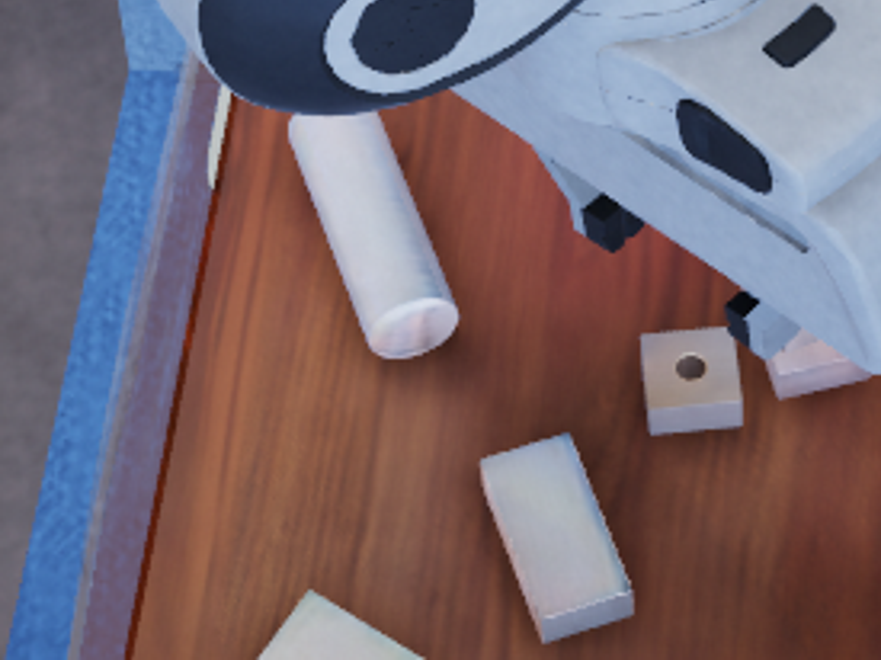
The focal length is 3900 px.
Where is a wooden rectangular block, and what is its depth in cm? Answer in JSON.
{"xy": [523, 498], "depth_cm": 118.8}
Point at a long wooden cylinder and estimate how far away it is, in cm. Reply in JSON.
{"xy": [376, 225], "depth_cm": 123.0}
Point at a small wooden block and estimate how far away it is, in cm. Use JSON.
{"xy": [696, 376], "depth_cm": 122.8}
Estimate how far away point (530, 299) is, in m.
1.250
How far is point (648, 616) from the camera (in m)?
1.180
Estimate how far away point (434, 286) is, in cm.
122.0
